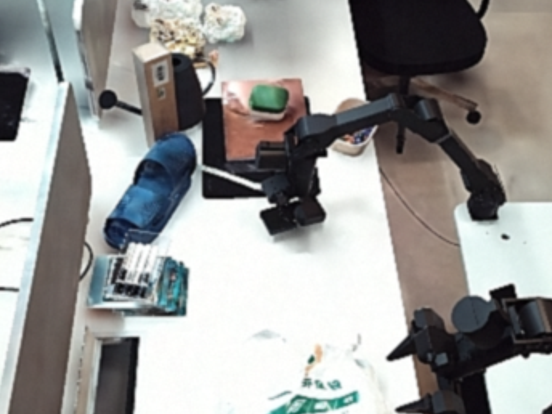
- dist the surface at (55,329) to the blue slipper at (143,209)?
- 0.41 m
- depth from camera for the blue slipper at (143,209)
- 1.78 m
- Give me the depth of the surface at (89,206).
- 1.82 m
- Who's farther from the camera here, the surface at (145,68) or the surface at (429,313)?
- the surface at (145,68)
- For the log: distance between the surface at (145,68) and the surface at (90,40)?
- 0.22 m
- Guess how far the surface at (90,40) is from the lens.
- 1.89 m
- Now find how far the surface at (361,26) is from the surface at (89,206).
- 1.39 m
